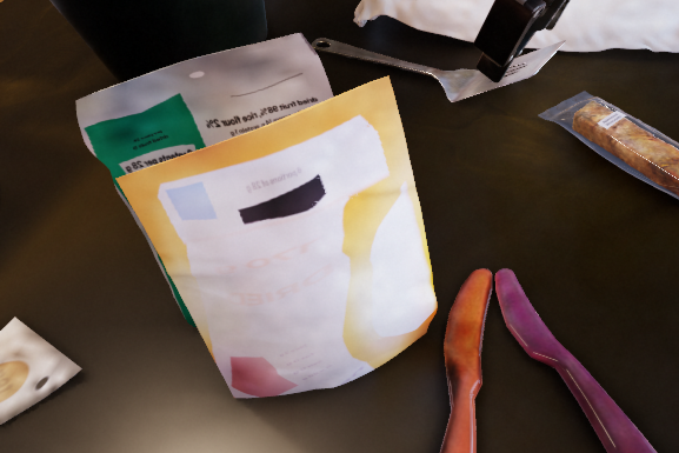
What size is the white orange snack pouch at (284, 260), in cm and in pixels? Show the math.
Real size ≈ 13.9 cm
Edge pixels: (182, 299), (421, 208)
Size in pixels = √((421 − 182)² + (299 − 208)²) = 256 px
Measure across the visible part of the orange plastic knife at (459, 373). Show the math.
Real size ≈ 2.1 cm
Edge pixels: (446, 372), (481, 375)
Size in pixels = √((481 − 446)² + (375 − 372)²) = 35 px
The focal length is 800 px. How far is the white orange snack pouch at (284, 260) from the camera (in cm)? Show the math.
Depth = focal length × real size ÷ size in pixels = 800 × 13.9 ÷ 256 = 43.4 cm
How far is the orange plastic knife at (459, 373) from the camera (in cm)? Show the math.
Depth = focal length × real size ÷ size in pixels = 800 × 2.1 ÷ 35 = 48.0 cm
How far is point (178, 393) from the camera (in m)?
0.52
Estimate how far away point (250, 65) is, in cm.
42.7
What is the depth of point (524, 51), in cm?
71.7
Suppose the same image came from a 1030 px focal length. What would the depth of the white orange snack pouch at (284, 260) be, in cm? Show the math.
Depth = focal length × real size ÷ size in pixels = 1030 × 13.9 ÷ 256 = 55.9 cm
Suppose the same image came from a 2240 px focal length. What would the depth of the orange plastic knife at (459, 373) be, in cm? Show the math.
Depth = focal length × real size ÷ size in pixels = 2240 × 2.1 ÷ 35 = 134.4 cm
